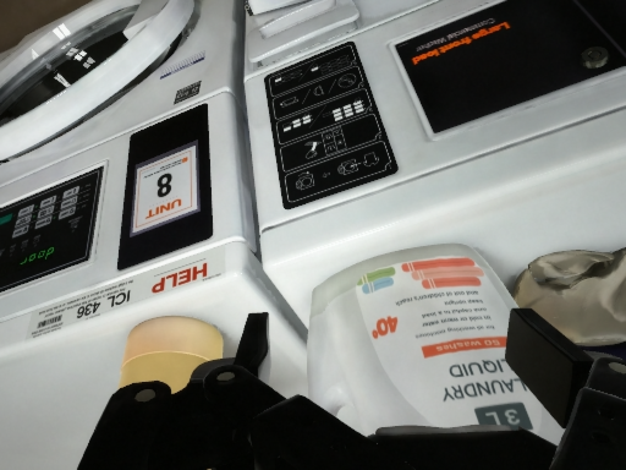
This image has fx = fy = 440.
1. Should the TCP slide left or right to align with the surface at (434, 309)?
right
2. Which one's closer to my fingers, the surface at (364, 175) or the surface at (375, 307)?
the surface at (375, 307)
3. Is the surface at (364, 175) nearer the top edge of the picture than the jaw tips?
yes
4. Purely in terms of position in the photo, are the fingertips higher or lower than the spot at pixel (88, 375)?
higher
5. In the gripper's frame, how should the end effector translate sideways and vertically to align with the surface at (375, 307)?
right by 2.8cm, then down by 7.2cm
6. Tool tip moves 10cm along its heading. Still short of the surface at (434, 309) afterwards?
yes
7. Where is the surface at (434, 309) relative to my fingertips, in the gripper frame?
right by 7.0cm, then down by 6.6cm, then forward by 14.9cm
